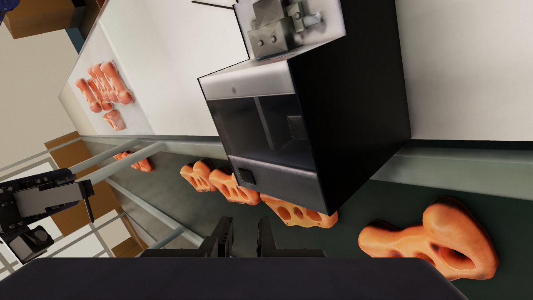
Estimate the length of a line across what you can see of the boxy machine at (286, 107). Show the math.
True size ≈ 18.6 cm
Endpoints: (211, 117), (406, 93)
Size in the image = √((406 − 211)² + (117 − 93)²) = 196 px
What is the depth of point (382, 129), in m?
0.256
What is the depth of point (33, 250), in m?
0.269
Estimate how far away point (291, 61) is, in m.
0.178
